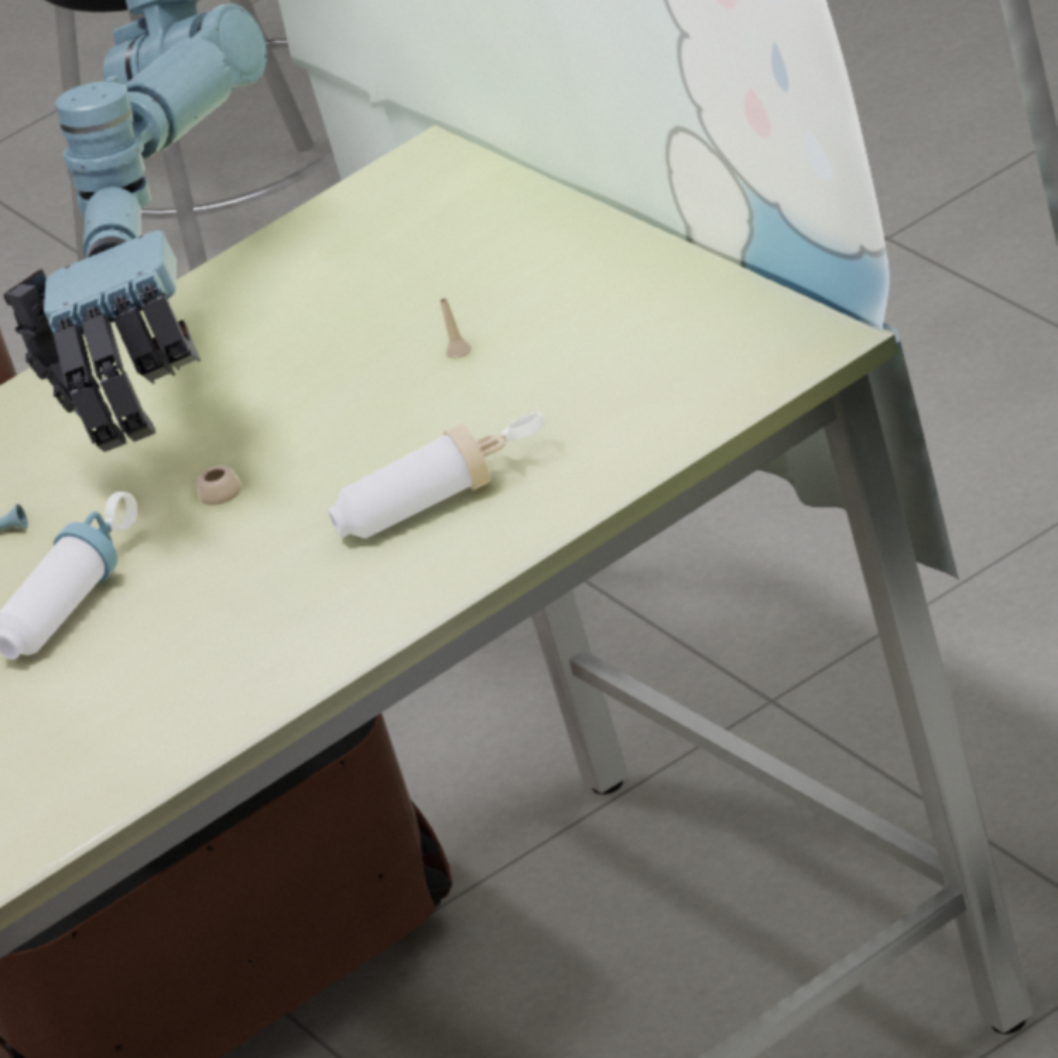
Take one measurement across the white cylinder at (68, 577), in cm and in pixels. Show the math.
Actual span ≈ 4.5 cm
Opposite edges: (46, 556), (86, 594)
Span in pixels = √((86 − 46)² + (594 − 556)²) = 55 px
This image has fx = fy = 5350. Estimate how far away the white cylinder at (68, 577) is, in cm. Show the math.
Distance = focal length × actual span / span in pixels = 5350 × 4.5 / 55 = 437.7 cm
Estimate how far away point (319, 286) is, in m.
4.747
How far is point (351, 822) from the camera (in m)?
5.015
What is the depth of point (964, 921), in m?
4.761
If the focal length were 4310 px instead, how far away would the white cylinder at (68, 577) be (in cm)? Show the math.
Distance = focal length × actual span / span in pixels = 4310 × 4.5 / 55 = 352.6 cm
